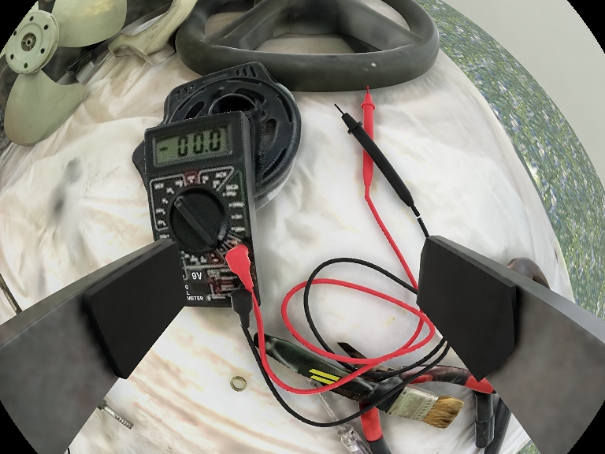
Which of these two is further from the camera: the curved cream component near column 159, row 39, the black multimeter near column 225, row 248? Reply in plain English.
=> The curved cream component is the more distant one.
Give the depth of the black handled paint brush near column 411, row 398 relative to the camera. Give it in centimeters. Reply in plain English.
=> 12.8 centimeters or so.
I want to know how far the black test probe near column 371, row 145 is from the camera. Give it in centimeters. Reply in plain English.
=> The black test probe near column 371, row 145 sits about 17.7 centimeters away.
Estimate the camera's range to the spot at column 536, row 266. Give it in centimeters. Reply in plain English.
=> Maybe 15.2 centimeters.
What depth does the camera see the spot at column 198, row 54 at in centimeters? Reply in plain English.
=> That's 20.2 centimeters.
